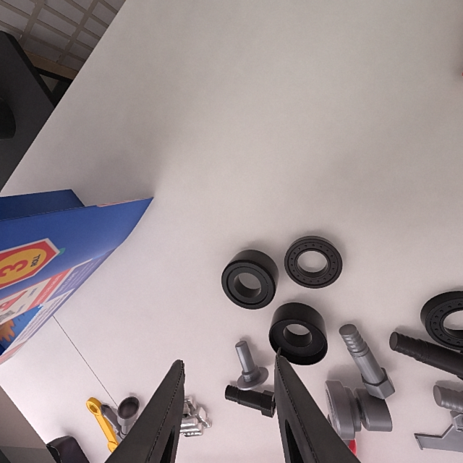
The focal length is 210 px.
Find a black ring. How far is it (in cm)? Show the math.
Position in the image: (327, 272)
Opposite edges: (313, 235), (313, 288)
Size in the image = 288 - 235 = 53 px
Actual size ~ 4.2 cm
Depth = focal length * actual size / size in the image = 210 * 4.2 / 53 = 16.6 cm
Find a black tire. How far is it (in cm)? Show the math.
Position in the image: (310, 319)
Opposite edges: (298, 302), (298, 365)
Size in the image = 365 - 302 = 63 px
Actual size ~ 5.0 cm
Depth = focal length * actual size / size in the image = 210 * 5.0 / 63 = 16.7 cm
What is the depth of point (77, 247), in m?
0.164
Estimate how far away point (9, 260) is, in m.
0.120
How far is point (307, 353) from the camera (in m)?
0.175
